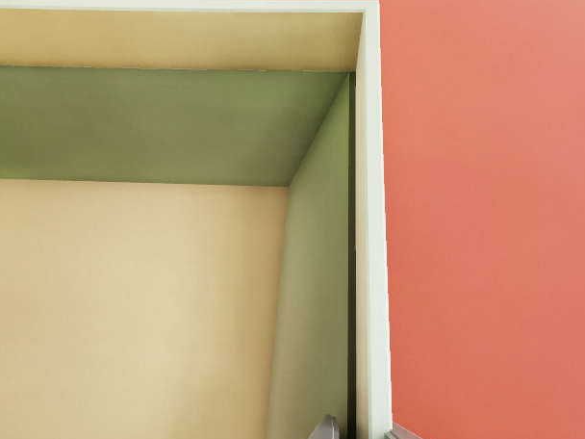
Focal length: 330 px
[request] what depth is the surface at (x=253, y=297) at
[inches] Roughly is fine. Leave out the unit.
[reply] 6
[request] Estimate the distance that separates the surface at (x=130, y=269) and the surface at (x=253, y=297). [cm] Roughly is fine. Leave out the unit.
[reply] 6
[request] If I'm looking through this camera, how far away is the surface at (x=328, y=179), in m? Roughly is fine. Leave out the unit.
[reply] 0.12
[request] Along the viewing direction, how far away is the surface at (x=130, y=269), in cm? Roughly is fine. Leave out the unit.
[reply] 15
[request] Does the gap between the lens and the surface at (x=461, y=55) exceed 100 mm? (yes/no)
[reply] Yes
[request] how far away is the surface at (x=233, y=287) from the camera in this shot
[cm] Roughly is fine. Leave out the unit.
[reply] 15
